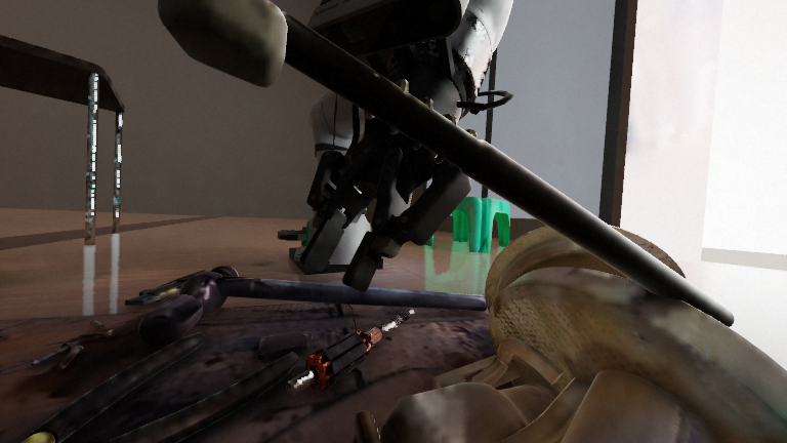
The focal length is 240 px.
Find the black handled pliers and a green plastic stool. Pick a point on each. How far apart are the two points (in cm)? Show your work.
Black handled pliers: at (172, 425), depth: about 10.9 cm
Green plastic stool: at (471, 214), depth: about 92.6 cm
Gap in the image plane: about 42.1 cm
Depth gap = 92.6 - 10.9 = 81.7 cm
Straight-line distance = sqrt(gap in the image plane^2 + depth gap^2) = sqrt(42.1^2 + 81.7^2) = 91.9 cm
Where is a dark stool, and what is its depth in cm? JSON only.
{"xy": [79, 77], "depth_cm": 63.9}
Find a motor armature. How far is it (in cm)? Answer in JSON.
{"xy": [336, 360], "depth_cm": 15.1}
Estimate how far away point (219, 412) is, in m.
0.12
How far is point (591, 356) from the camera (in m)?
0.09
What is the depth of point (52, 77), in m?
0.65
